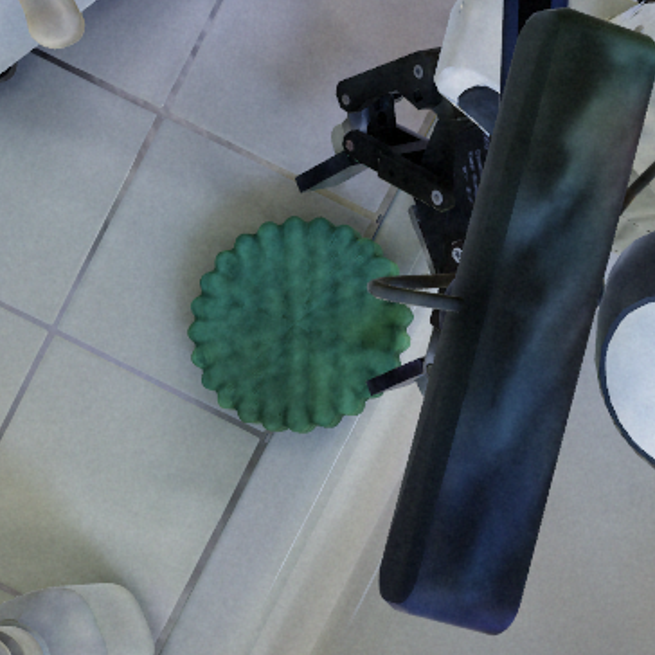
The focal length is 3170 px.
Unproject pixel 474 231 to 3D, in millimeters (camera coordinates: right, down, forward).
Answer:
(41, -27, 880)

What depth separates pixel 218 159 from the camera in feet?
4.722

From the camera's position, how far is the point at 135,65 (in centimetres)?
144.6

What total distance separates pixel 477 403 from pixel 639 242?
24.2 centimetres

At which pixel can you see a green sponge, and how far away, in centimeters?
(270,299), 138.9 centimeters

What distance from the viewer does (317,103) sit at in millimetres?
1436

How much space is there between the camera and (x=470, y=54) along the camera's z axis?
1168 mm

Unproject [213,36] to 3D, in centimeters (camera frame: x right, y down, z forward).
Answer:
(-5.2, -13.2, 144.4)

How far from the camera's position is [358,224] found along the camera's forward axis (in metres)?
1.430

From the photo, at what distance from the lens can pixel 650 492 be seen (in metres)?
1.605

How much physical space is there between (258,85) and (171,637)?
0.253 m

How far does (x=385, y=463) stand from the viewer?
1.531 metres

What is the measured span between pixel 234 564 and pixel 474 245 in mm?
568

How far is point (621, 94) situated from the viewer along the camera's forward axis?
2.867 ft

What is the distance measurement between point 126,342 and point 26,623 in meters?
0.189
